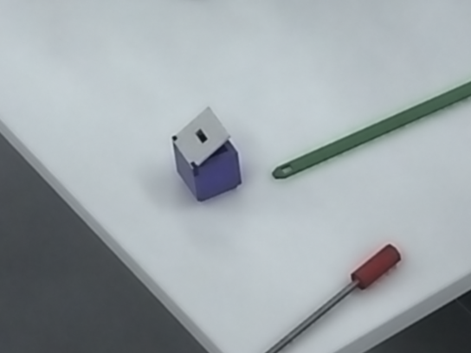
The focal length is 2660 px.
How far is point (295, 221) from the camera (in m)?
2.231
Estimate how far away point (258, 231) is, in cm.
222.7
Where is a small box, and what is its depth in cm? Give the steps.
Position in the image: (206, 149)
Edge pixels: (185, 127), (229, 190)
Span in the image = sqrt((229 - 185)^2 + (190 - 127)^2) = 77 px
Physical span ≈ 6.6 cm
Distance = focal length * physical span / span in the image = 2660 * 6.6 / 77 = 228.0 cm
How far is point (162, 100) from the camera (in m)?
2.367
